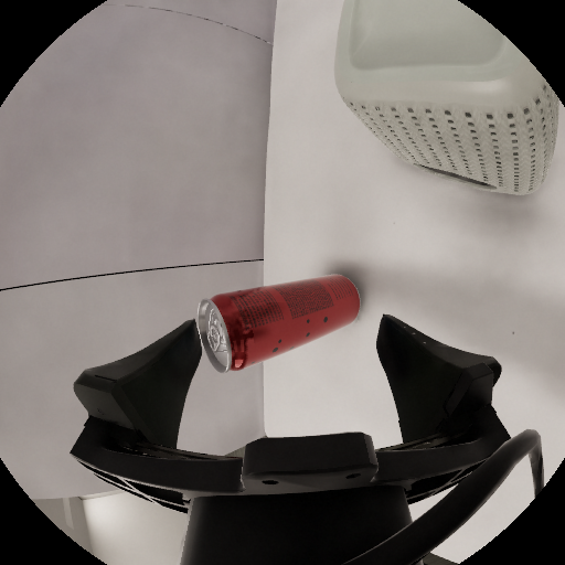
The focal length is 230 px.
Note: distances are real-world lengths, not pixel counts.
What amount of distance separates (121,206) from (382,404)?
362 millimetres

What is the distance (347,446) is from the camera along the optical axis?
2.6cm

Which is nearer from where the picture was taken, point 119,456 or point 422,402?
point 119,456

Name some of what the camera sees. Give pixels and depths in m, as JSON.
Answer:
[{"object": "red soda can", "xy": [245, 342], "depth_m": 0.135}, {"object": "green basket", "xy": [424, 72], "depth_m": 0.055}]

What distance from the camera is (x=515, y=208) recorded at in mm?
97

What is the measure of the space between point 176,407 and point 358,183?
0.23 m

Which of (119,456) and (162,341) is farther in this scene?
(162,341)

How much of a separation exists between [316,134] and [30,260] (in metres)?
0.36

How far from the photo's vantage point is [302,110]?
0.779ft

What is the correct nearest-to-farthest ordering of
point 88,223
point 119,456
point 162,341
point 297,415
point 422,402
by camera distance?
point 119,456 → point 422,402 → point 162,341 → point 88,223 → point 297,415

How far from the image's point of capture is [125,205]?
0.672ft

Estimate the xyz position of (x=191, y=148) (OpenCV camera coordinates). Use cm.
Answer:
(-11.3, -16.6, 23.4)

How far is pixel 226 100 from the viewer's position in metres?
0.24

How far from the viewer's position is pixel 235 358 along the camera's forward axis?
135 millimetres

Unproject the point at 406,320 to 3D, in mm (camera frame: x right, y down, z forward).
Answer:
(112, 34, 185)

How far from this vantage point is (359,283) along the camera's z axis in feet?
0.73

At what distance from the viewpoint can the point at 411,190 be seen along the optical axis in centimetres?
16.4

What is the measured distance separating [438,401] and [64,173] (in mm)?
339
